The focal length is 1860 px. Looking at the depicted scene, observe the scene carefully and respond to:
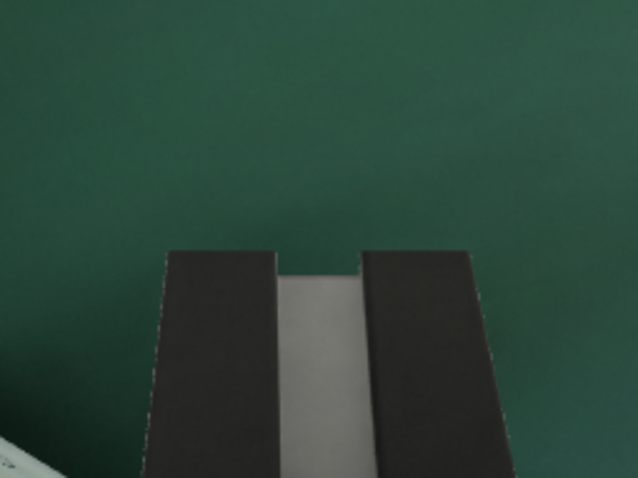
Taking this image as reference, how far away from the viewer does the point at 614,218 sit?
186mm

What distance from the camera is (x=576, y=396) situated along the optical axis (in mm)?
184

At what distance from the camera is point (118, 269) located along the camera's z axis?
18.7 centimetres

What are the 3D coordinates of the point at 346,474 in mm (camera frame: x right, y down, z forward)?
(1, 13, 99)

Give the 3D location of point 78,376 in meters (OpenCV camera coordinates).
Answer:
(-0.024, 0.014, 0.186)

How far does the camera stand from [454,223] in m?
0.186

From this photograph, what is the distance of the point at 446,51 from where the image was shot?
0.189 meters

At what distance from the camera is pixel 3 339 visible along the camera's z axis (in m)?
0.186

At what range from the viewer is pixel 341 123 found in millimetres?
188

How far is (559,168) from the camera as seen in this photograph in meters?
0.187

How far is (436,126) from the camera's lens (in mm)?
188
